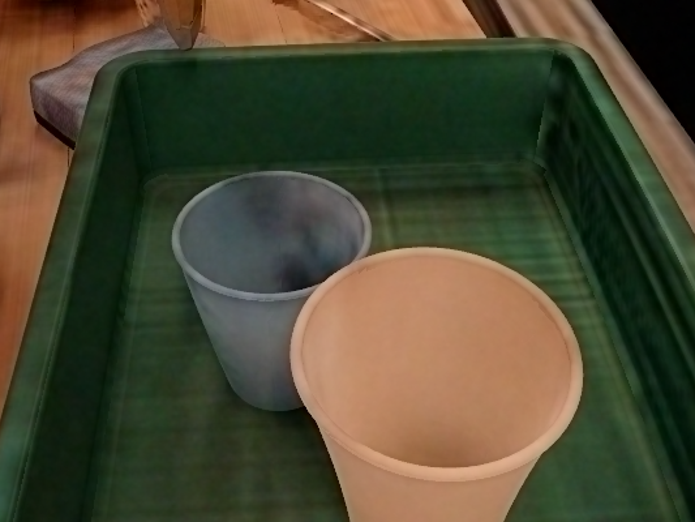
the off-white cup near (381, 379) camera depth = 32.8 cm
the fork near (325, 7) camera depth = 66.6 cm
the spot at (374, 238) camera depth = 48.3 cm
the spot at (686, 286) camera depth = 35.1 cm
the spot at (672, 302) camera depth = 36.5 cm
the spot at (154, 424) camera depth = 38.9 cm
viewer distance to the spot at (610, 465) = 37.6 cm
